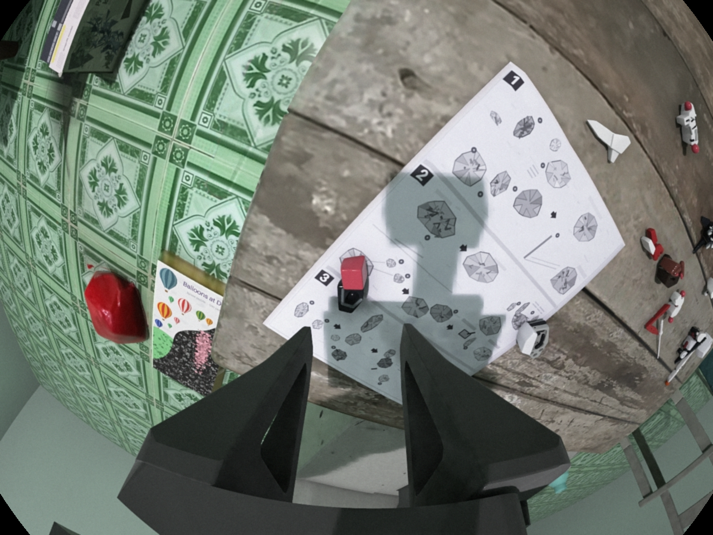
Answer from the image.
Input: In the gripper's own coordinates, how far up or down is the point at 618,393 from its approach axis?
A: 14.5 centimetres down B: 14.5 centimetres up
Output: A: 14.5 centimetres down
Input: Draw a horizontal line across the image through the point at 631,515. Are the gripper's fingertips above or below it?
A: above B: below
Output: A: above
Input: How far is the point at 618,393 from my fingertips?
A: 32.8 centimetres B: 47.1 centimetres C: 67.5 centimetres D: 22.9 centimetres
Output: A: 32.8 centimetres
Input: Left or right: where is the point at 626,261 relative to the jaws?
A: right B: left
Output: A: right
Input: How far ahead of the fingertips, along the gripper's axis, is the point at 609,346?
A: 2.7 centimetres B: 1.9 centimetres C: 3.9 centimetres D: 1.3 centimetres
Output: C: 3.9 centimetres
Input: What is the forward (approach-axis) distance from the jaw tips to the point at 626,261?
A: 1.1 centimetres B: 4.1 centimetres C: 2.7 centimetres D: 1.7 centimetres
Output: B: 4.1 centimetres
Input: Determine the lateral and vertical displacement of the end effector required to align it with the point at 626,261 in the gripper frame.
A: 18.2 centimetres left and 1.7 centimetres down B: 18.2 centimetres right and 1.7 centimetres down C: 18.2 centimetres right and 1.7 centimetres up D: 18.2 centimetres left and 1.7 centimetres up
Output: C: 18.2 centimetres right and 1.7 centimetres up
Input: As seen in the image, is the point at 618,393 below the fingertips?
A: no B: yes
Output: B: yes
